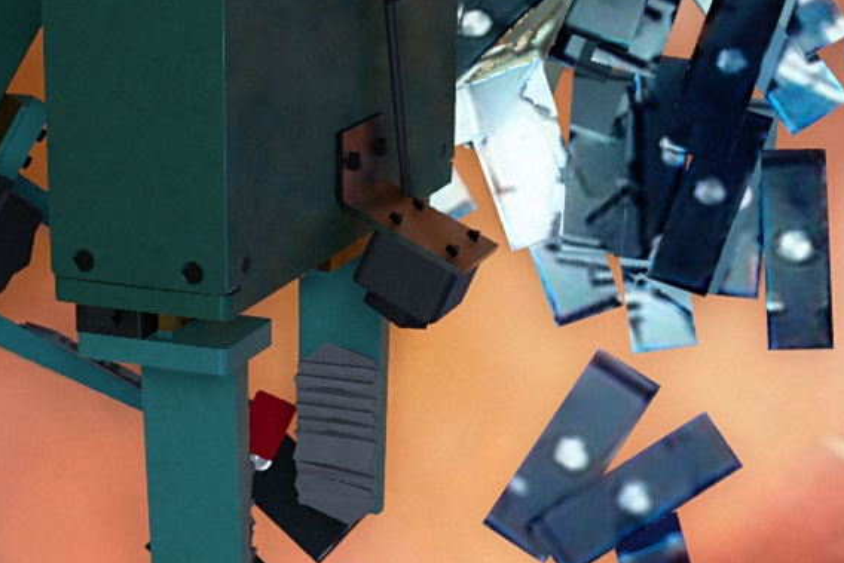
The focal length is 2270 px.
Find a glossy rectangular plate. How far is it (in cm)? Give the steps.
Pixel: (812, 80)
Endpoints: (765, 97), (819, 57)
Span in the image = sqrt((819 - 765)^2 + (97 - 57)^2) = 67 px
Real span ≈ 2.1 cm
Depth = focal length * real span / span in the image = 2270 * 2.1 / 67 = 71.1 cm
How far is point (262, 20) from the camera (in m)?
0.497
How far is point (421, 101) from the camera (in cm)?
60.0
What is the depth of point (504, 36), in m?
0.693
